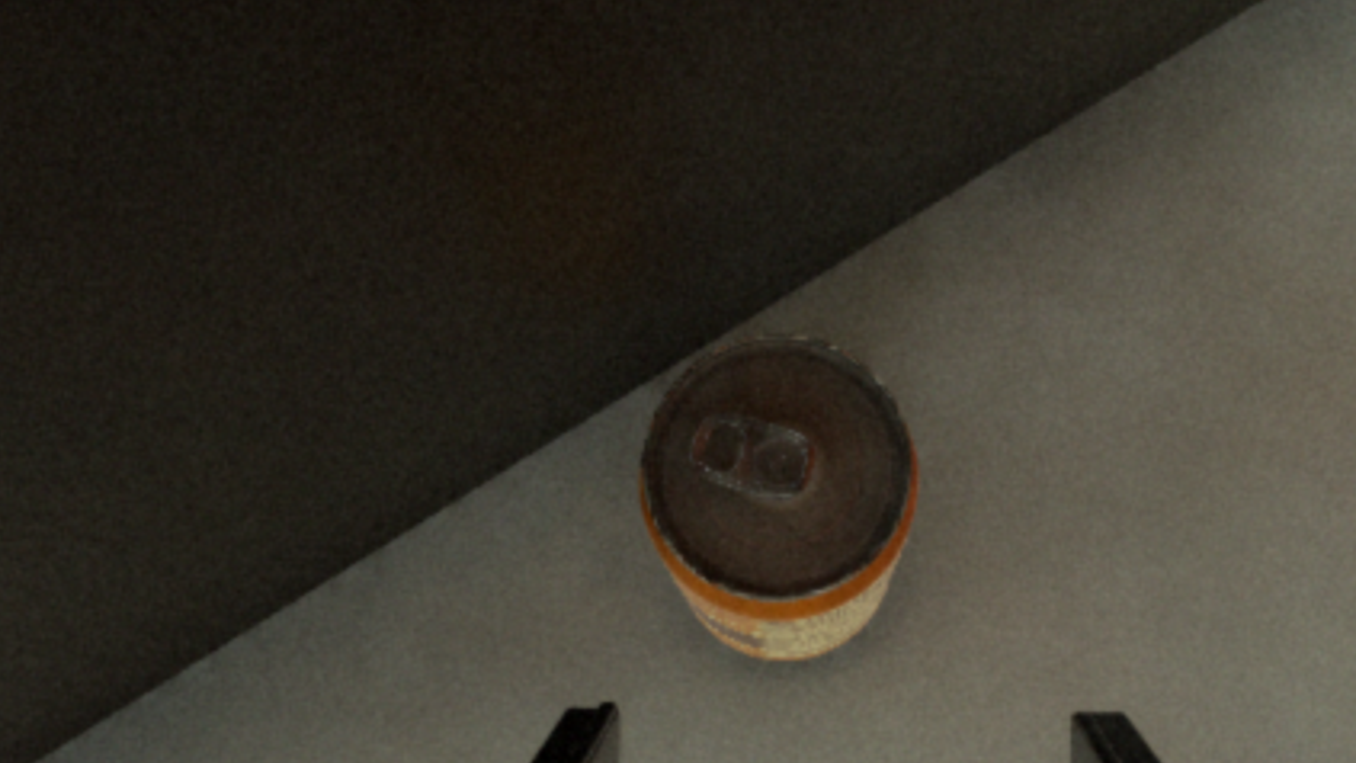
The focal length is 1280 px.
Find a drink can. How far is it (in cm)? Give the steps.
Location: (770, 517)
Endpoints: (644, 441), (903, 545)
Apparent size = √((903 - 644)² + (545 - 441)²) = 279 px
True size ≈ 5.5 cm
Distance from the camera = focal length × true size / apparent size = 1280 × 5.5 / 279 = 25.2 cm
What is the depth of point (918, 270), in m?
0.379
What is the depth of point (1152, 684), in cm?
33.5
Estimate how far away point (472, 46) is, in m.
0.195
